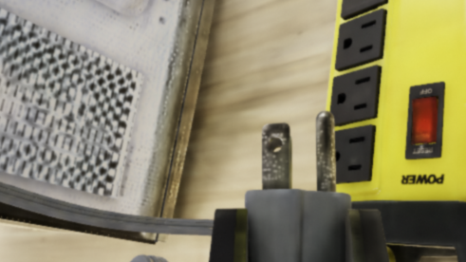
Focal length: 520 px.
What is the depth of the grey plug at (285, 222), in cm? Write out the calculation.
Real size ≈ 2.2 cm
Edge pixels: (247, 222), (345, 222)
Size in pixels = 345 − 247 = 98 px
Depth = focal length × real size / size in pixels = 520 × 2.2 / 98 = 11.7 cm
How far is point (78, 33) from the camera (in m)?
0.31
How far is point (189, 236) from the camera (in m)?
0.36
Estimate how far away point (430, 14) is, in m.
0.23
